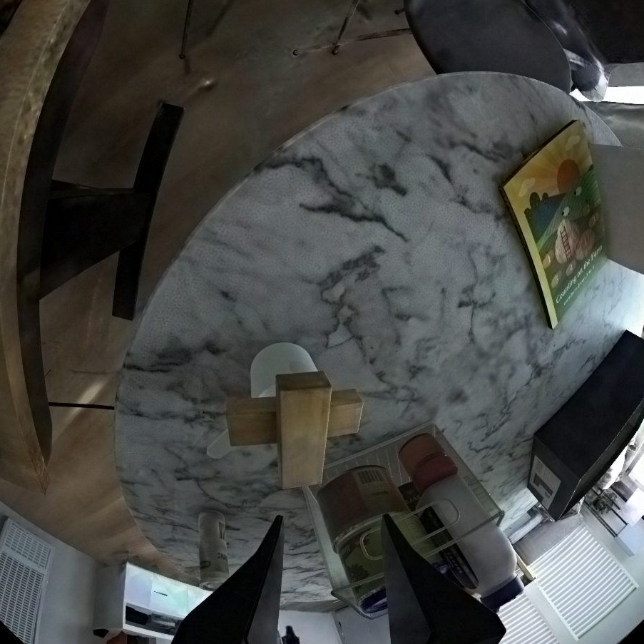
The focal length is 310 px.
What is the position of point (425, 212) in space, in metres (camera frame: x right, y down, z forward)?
(0.073, -0.076, 0.199)

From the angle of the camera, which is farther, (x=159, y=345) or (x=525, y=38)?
(x=525, y=38)

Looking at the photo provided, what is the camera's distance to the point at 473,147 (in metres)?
0.186

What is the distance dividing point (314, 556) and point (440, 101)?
560 mm

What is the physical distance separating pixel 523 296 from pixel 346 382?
0.640ft

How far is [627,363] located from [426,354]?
0.474 meters

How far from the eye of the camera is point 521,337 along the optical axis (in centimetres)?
28.4

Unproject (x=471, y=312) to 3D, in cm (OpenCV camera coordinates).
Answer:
(13.0, -0.7, 24.7)

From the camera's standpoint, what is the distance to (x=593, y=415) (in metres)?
0.345

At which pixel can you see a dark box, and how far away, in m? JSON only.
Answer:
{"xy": [629, 389], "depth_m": 0.324}

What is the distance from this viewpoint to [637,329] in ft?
1.414

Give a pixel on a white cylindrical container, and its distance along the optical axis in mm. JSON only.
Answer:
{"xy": [208, 530], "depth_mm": 246}

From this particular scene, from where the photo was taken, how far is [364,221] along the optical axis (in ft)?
0.626

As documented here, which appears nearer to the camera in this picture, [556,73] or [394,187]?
[394,187]

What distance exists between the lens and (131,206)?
0.551 meters

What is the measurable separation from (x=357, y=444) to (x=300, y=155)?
0.247 m

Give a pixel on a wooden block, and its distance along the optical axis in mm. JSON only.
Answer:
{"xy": [296, 417], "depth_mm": 142}

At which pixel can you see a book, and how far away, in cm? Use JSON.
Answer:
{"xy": [562, 240], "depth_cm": 23.5}

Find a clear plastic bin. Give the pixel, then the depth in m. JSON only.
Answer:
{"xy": [408, 465], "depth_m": 0.250}

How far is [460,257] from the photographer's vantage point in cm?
22.1

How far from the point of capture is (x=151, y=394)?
20.1 centimetres

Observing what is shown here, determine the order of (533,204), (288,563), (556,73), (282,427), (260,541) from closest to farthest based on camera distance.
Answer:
(282,427) → (533,204) → (260,541) → (288,563) → (556,73)
